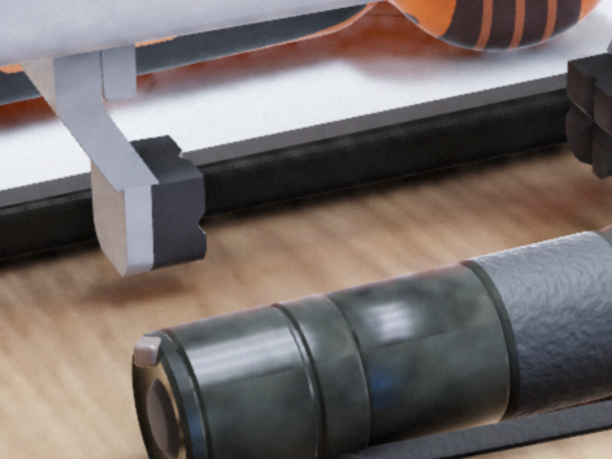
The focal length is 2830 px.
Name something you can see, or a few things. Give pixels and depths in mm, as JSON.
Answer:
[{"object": "black flashlight", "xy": [406, 362], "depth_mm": 407}]

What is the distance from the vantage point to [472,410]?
414 mm

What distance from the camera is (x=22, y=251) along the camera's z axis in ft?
1.645

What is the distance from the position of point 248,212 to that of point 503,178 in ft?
0.159

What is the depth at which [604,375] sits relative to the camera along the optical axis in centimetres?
42.0

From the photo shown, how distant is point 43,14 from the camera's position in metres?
0.439

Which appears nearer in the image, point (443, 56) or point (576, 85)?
point (576, 85)

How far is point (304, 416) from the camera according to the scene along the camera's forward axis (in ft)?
1.319

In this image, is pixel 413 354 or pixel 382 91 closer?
pixel 413 354

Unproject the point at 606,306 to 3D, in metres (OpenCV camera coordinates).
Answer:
(0.044, 0.011, 0.417)

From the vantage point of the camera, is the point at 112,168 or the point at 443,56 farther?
the point at 443,56

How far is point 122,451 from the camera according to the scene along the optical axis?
43.0 cm

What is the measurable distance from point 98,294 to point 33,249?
0.020m

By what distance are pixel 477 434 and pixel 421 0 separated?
162mm

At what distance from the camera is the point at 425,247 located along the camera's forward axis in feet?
1.637

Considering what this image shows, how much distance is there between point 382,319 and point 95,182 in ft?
0.299

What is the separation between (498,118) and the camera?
531mm

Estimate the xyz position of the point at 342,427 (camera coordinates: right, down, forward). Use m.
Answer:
(0.005, 0.028, 0.405)
